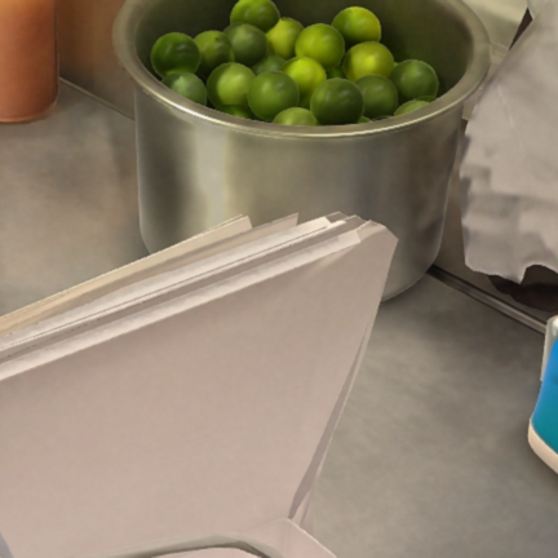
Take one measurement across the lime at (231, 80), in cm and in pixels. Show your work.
Physical size ≈ 2.1 cm
Endpoints: (231, 63), (231, 104)
Size in the image = 104 − 63 = 41 px
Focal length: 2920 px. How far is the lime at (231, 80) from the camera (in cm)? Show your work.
Depth = focal length × physical size / size in the image = 2920 × 2.1 / 41 = 149.6 cm
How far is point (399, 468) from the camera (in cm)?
131.5
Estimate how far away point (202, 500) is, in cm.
105.4
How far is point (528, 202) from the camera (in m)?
1.389
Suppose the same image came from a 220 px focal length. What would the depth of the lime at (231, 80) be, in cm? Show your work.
Depth = focal length × physical size / size in the image = 220 × 2.1 / 41 = 11.3 cm
